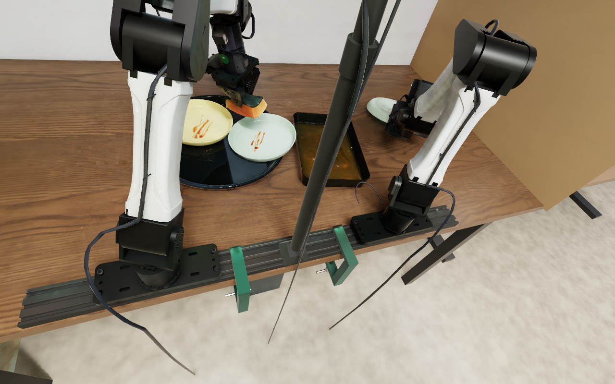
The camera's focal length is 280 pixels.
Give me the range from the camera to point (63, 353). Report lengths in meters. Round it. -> 1.02
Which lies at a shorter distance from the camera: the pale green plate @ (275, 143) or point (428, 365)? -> pale green plate @ (275, 143)
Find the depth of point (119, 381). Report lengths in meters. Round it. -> 1.00
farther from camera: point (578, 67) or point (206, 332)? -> point (206, 332)
